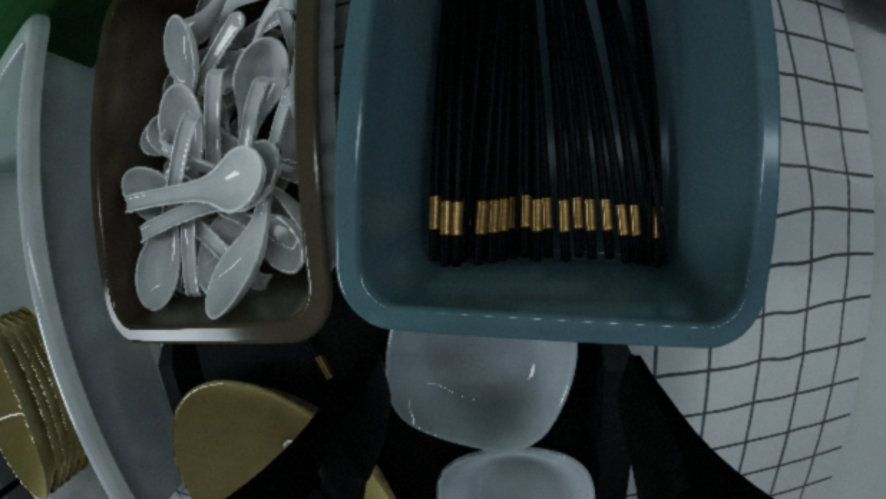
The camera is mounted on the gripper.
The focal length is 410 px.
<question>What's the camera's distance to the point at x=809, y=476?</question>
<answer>30.7 centimetres.</answer>
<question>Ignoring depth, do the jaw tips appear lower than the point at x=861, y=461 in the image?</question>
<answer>No.</answer>
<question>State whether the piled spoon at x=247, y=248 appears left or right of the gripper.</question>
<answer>Left.</answer>
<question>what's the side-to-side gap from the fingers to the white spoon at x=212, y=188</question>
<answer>Left by 18.8 centimetres.</answer>
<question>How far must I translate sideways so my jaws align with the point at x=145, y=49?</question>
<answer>Left by 30.4 centimetres.</answer>
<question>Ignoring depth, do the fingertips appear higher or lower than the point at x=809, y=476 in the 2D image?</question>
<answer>Higher.</answer>
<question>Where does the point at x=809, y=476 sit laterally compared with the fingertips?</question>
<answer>Right by 32.2 centimetres.</answer>
